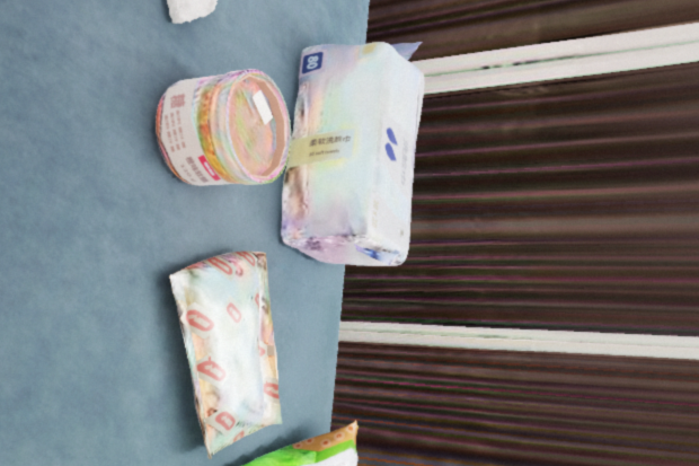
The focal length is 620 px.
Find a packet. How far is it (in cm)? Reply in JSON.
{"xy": [233, 336], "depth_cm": 48.4}
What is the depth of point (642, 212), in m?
0.989
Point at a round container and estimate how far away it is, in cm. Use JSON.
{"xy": [202, 163], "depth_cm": 45.1}
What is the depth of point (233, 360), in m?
0.483
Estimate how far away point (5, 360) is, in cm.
34.9
